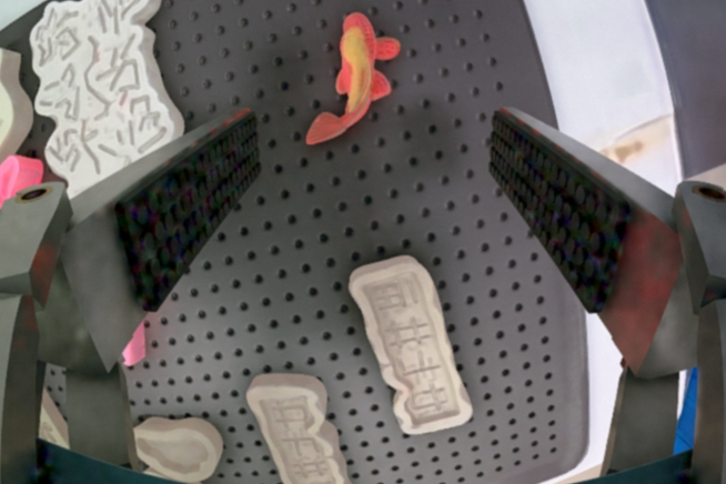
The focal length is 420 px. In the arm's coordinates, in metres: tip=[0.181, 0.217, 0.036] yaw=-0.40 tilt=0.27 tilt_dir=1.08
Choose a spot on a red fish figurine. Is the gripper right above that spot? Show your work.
Red fish figurine: at (365, 88)
Spot straight below the gripper: (372, 140)
Offset right in the picture ≈ -0.003 m
Offset up in the picture ≈ 0.025 m
Picture right, in the arm's axes = (cos(yaw), sin(yaw)) = (cos(-0.40), sin(-0.40)) = (0.921, -0.389)
Picture up, in the arm's axes = (-sin(yaw), cos(yaw)) = (0.389, 0.921)
Move = offset right × picture right + offset up × picture up = -0.003 × (0.921, -0.389) + 0.025 × (0.389, 0.921) = (0.007, 0.024) m
Goal = tip + move = (0.181, 0.217) + (0.007, 0.024) = (0.188, 0.241) m
Distance to move = √(0.007² + 0.024²) = 0.025 m
Lined up (within 0.02 m)? 0.025 ≥ 0.02, so no
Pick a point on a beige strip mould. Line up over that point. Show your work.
Beige strip mould: at (414, 334)
Spot straight below the gripper: (372, 140)
Offset right in the picture ≈ 0.021 m
Offset up in the picture ≈ -0.096 m
Picture right, in the arm's axes = (cos(yaw), sin(yaw)) = (cos(-0.40), sin(-0.40)) = (0.921, -0.389)
Picture up, in the arm's axes = (-sin(yaw), cos(yaw)) = (0.389, 0.921)
Move = offset right × picture right + offset up × picture up = 0.021 × (0.921, -0.389) + (-0.096) × (0.389, 0.921) = (-0.018, -0.097) m
Goal = tip + move = (0.181, 0.217) + (-0.018, -0.097) = (0.163, 0.120) m
Distance to move = √((-0.018)² + (-0.097)²) = 0.099 m
Lined up already (within 0.02 m)? 0.099 ≥ 0.02, so no
